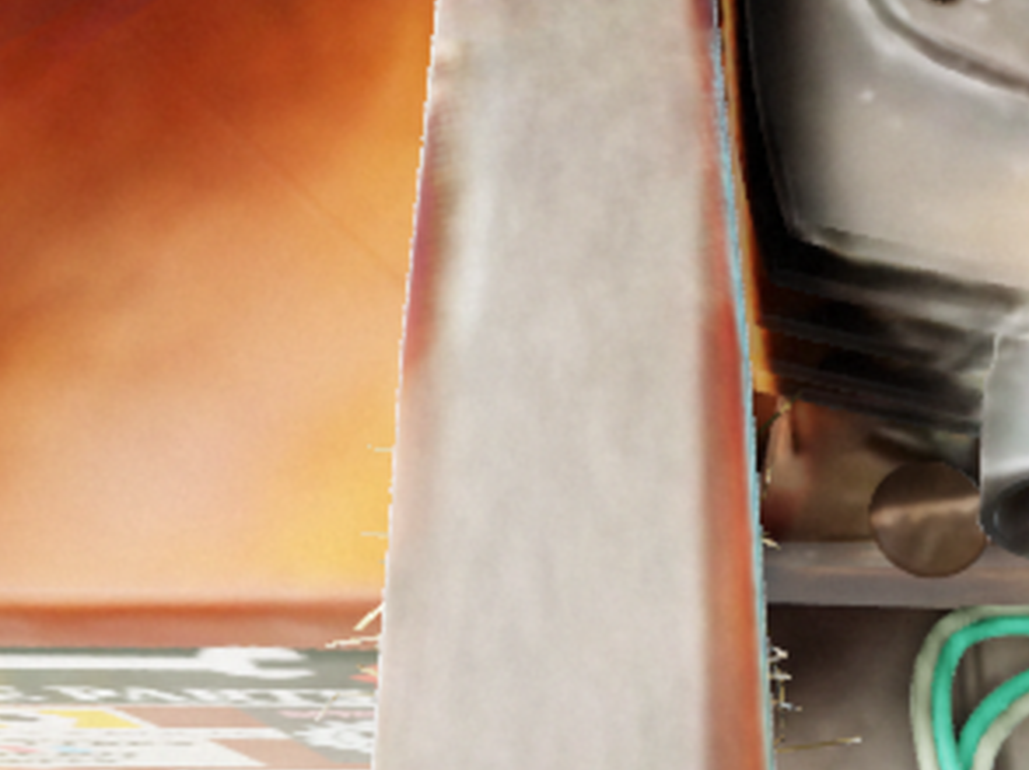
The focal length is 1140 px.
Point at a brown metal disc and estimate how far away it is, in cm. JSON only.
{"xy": [901, 509], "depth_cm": 24.9}
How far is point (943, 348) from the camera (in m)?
0.19
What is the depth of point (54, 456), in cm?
15.7
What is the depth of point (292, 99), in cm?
17.7
